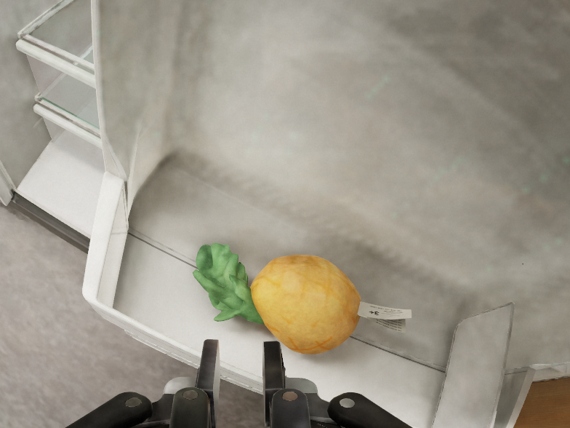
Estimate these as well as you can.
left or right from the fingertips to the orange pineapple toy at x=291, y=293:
right
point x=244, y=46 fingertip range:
18.7 cm
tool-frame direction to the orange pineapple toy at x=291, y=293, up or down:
down
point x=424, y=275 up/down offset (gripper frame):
down 4.3 cm
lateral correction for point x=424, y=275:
right 19.7 cm
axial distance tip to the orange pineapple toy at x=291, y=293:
10.8 cm
